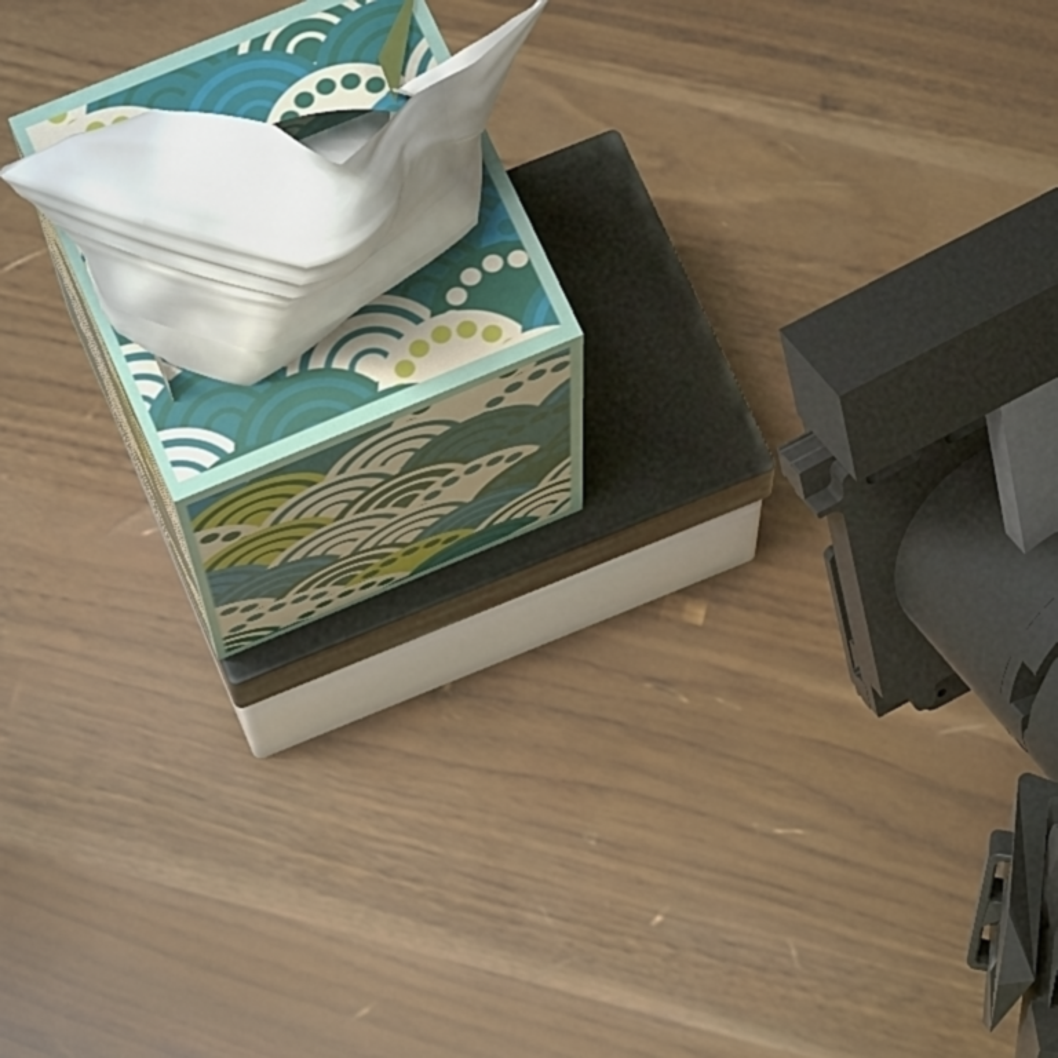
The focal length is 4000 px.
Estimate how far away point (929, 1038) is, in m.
1.144
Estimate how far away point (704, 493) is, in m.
1.112
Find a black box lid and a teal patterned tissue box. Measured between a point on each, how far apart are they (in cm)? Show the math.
Black box lid: pixel (649, 369), depth ≈ 112.4 cm
Teal patterned tissue box: pixel (400, 427), depth ≈ 99.1 cm
Difference across the image ≈ 6.9 cm
Depth difference = 112.4 - 99.1 = 13.3 cm
Straight-line distance = sqrt(difference across the image^2 + depth difference^2) = sqrt(6.9^2 + 13.3^2) = 15.0 cm
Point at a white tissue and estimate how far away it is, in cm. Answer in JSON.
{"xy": [188, 245], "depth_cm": 94.1}
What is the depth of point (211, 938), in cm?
115.6
